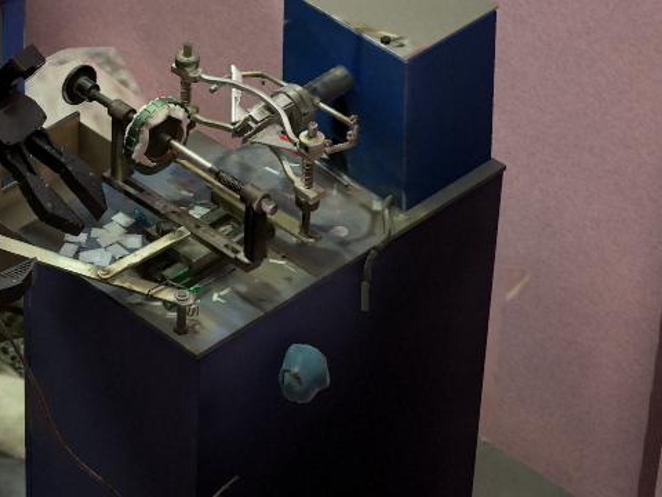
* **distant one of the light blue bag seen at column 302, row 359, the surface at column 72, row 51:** the surface at column 72, row 51
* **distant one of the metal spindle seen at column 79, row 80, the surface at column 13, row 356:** the surface at column 13, row 356
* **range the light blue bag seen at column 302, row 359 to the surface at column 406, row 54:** 0.39 metres
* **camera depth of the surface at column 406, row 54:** 4.19 metres
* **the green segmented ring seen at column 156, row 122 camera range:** 4.14 metres
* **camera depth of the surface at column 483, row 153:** 4.39 metres
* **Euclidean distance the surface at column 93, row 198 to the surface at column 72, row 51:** 1.13 metres
